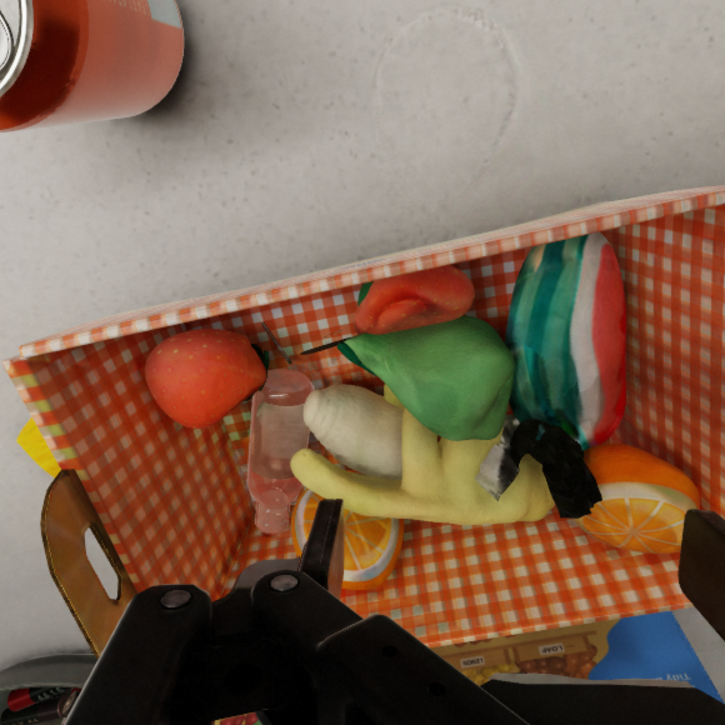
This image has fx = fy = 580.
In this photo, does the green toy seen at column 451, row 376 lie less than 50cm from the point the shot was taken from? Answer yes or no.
yes
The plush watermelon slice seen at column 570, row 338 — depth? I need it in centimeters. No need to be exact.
23
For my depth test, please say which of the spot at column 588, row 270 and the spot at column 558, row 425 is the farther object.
spot at column 558, row 425
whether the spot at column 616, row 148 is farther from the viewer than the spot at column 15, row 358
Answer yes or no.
yes
